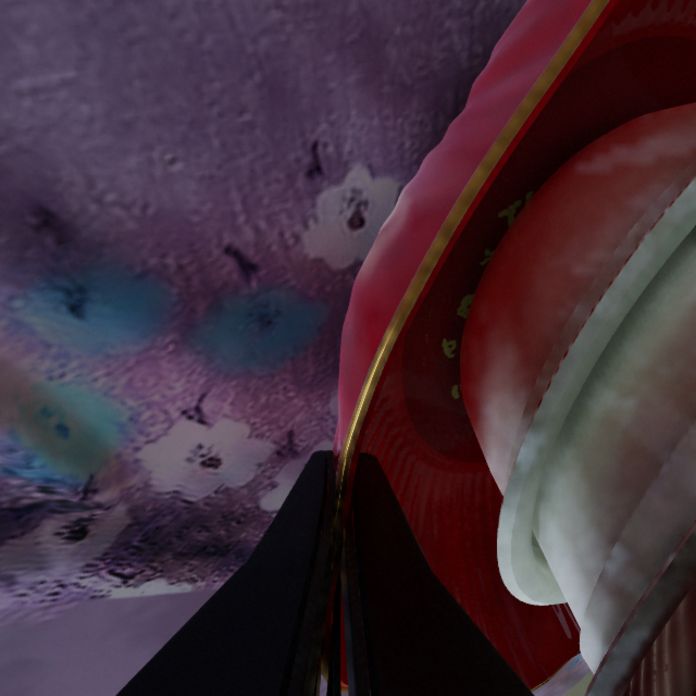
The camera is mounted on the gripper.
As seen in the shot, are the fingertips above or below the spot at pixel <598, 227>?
below
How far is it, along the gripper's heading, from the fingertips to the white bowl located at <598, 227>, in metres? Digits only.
0.023
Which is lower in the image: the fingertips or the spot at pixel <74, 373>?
the fingertips
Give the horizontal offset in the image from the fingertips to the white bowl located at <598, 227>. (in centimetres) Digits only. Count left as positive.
-4.4
